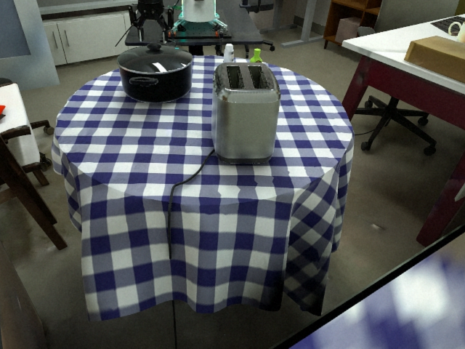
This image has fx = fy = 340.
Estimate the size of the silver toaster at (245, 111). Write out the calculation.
True span: about 26.5 cm
Edges: (244, 163), (247, 62)
Span in pixels = sqrt((247 - 244)^2 + (163 - 62)^2) = 101 px
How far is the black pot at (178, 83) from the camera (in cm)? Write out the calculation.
True span: about 22.9 cm
Edges: (122, 84), (191, 82)
Span in pixels = sqrt((191 - 122)^2 + (84 - 82)^2) = 69 px
Distance = focal length * true span / span in pixels = 340 * 22.9 / 69 = 112.8 cm
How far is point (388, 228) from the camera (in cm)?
168.8
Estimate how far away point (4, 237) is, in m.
1.603
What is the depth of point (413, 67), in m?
1.379
